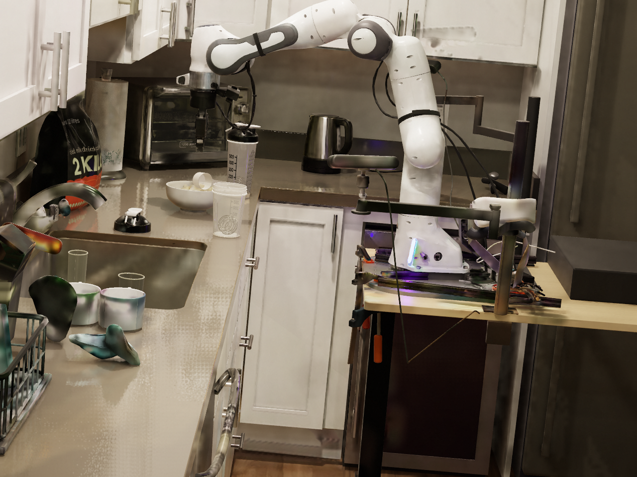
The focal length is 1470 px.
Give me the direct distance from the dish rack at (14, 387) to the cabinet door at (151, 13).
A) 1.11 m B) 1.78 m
B) 1.78 m
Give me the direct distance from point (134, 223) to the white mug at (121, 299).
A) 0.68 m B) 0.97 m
B) 0.97 m
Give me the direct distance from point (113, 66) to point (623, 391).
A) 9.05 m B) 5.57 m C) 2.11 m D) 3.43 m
C) 2.11 m
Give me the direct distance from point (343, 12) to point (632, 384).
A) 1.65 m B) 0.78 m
A) 1.65 m
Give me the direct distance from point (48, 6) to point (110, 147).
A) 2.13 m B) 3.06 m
A) 2.13 m
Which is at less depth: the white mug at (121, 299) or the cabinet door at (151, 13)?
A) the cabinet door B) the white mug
B) the white mug
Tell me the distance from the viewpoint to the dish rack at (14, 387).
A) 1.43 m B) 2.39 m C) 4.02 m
B) 2.39 m
